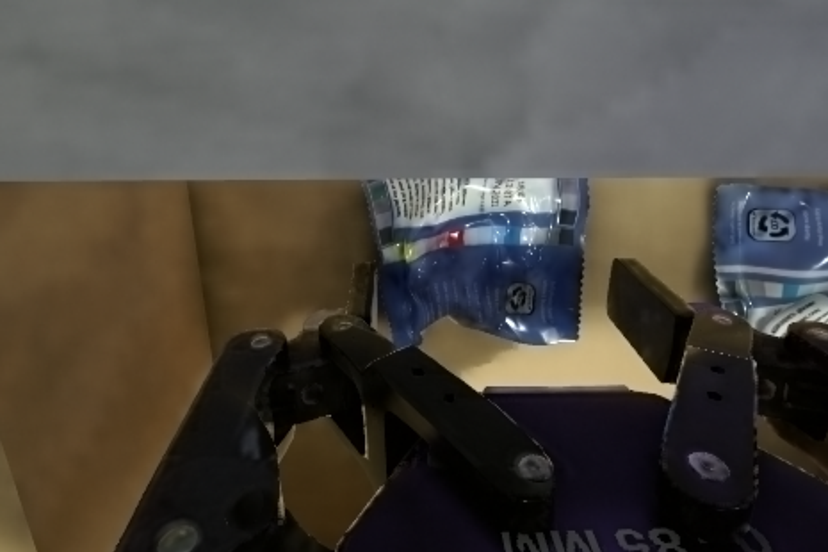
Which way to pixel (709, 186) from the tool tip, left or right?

Right, judging by the image.

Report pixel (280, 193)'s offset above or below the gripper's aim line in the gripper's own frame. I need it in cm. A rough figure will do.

Move the gripper 3cm up.

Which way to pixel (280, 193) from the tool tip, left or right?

Left, judging by the image.

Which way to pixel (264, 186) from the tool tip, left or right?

Left, judging by the image.

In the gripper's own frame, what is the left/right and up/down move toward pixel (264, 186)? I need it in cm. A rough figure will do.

It's 8cm to the left and 3cm up.

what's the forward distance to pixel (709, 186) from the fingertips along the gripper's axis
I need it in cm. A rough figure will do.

Looks like 1cm.

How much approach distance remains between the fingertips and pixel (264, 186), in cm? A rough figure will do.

About 1cm, forward only.

